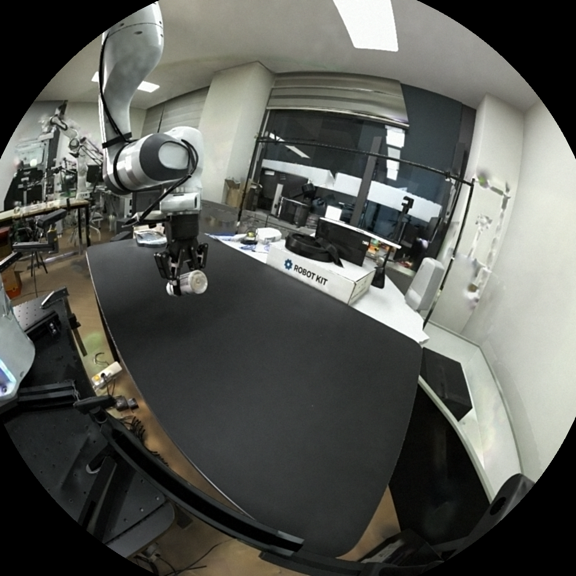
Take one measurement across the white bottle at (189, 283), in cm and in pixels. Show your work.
Actual size ≈ 4.9 cm
Edges: (187, 272), (192, 295)
Apparent size = √((192 - 187)² + (295 - 272)²) = 24 px
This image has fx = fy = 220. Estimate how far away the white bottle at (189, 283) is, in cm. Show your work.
Distance from the camera = focal length × actual size / apparent size = 220 × 4.9 / 24 = 44.9 cm
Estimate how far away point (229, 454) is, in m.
0.242
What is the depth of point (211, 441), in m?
0.252
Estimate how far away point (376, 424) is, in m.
0.334
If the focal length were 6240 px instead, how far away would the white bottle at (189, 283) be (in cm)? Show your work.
Distance from the camera = focal length × actual size / apparent size = 6240 × 4.9 / 24 = 1274.0 cm
